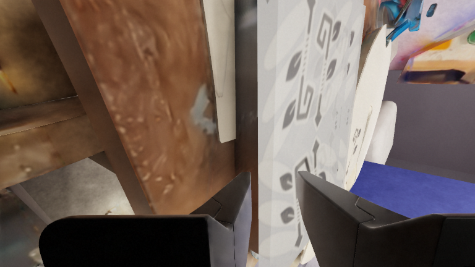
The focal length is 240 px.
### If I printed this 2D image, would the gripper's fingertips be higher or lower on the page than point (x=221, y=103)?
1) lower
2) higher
1

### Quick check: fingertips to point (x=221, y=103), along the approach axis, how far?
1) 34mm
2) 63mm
2

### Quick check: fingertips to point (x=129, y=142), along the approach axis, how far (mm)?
13mm

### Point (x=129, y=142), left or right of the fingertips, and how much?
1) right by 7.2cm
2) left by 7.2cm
2

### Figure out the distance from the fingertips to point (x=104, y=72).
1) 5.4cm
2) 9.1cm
2

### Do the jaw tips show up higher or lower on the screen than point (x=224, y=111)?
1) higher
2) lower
2

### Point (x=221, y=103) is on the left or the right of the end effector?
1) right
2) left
2

